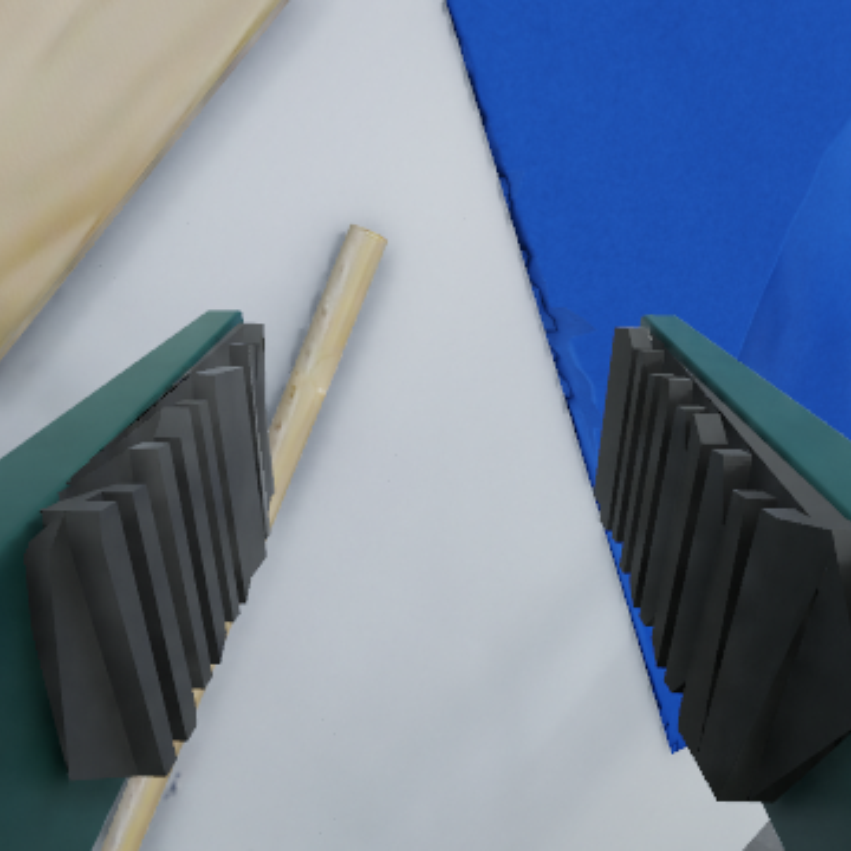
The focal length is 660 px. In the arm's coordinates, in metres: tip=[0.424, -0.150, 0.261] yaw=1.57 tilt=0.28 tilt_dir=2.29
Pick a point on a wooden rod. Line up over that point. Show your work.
Wooden rod: at (296, 421)
Where the gripper would land: (339, 303)
Error right in the picture ≈ -0.018 m
Error up in the picture ≈ -0.045 m
Picture right, in the arm's axes = (cos(yaw), sin(yaw)) = (cos(1.57), sin(1.57)) = (0.001, 1.000)
Picture up, in the arm's axes = (-sin(yaw), cos(yaw)) = (-1.000, 0.001)
Move = error right * picture right + error up * picture up = -0.018 * (0.001, 1.000) + (-0.045) * (-1.000, 0.001) = (0.045, -0.018) m
Target = tip + move = (0.424, -0.150) + (0.045, -0.018) = (0.469, -0.168) m
Length of the move = sqrt(0.045^2 + (-0.018)^2) = 0.048 m
Lined up already (within 0.02 m)? 0.048 >= 0.02, so no
